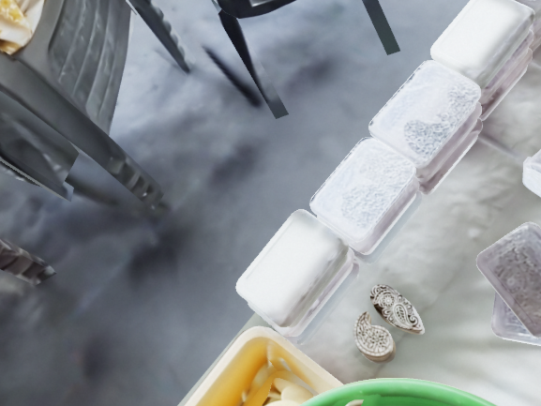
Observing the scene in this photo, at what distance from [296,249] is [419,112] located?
24.8 centimetres

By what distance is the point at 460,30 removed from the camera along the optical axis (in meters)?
1.024

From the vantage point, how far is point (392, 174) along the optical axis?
0.973 m

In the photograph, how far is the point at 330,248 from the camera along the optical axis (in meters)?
0.947

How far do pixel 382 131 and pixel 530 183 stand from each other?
0.226m

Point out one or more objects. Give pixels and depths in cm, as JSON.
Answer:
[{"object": "packed box", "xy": [417, 120], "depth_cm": 99.2}]

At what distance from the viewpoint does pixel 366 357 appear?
1.014m

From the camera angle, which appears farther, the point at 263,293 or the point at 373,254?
the point at 373,254

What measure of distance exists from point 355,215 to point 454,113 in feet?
0.619

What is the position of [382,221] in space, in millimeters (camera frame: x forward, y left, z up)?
(991, -148, -24)

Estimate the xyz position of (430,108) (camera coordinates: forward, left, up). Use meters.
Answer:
(0.994, -0.215, 0.127)

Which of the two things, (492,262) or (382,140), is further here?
(382,140)

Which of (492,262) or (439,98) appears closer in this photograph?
(492,262)

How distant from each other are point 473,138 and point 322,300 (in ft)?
1.053

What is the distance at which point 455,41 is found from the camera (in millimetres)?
1020

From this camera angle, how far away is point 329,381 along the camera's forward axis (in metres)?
0.928

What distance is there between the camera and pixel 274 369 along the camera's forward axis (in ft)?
3.410

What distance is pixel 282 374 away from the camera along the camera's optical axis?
104.2 centimetres
